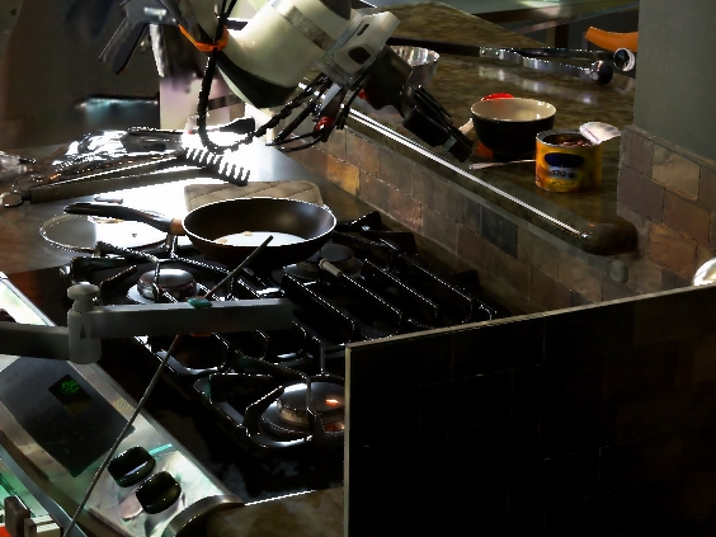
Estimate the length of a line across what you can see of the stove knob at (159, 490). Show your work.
Real size ~ 4.6 cm
Edges: (142, 508), (173, 478)
Apparent size = sqrt((173 - 142)**2 + (508 - 478)**2) = 43 px
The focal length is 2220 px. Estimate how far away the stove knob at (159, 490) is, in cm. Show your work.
Distance from the camera = focal length * real size / apparent size = 2220 * 4.6 / 43 = 237.5 cm
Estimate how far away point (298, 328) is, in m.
2.665
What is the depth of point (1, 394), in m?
2.701
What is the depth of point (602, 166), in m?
2.922
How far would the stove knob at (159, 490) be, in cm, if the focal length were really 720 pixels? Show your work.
Distance from the camera = focal length * real size / apparent size = 720 * 4.6 / 43 = 77.0 cm
